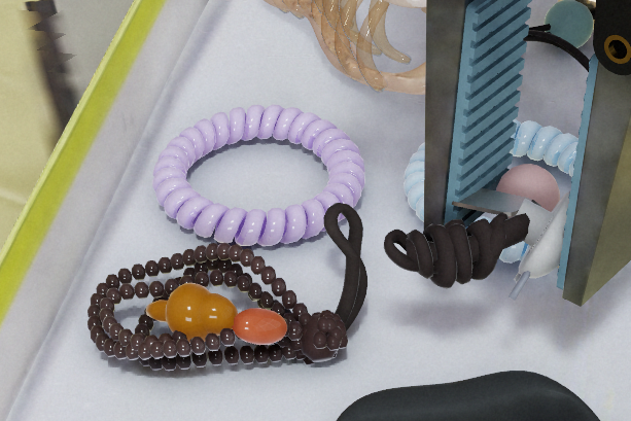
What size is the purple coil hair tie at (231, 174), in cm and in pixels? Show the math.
Physical size ≈ 5.4 cm
Edges: (153, 174), (364, 174)
Size in pixels = 364 - 153 = 211 px
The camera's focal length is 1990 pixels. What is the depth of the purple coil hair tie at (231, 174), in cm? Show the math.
Depth = focal length * physical size / size in pixels = 1990 * 5.4 / 211 = 50.9 cm
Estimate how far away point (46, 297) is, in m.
0.466
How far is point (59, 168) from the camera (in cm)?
47.0
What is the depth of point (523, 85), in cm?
55.4
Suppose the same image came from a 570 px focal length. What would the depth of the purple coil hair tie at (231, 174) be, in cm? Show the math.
Depth = focal length * physical size / size in pixels = 570 * 5.4 / 211 = 14.6 cm
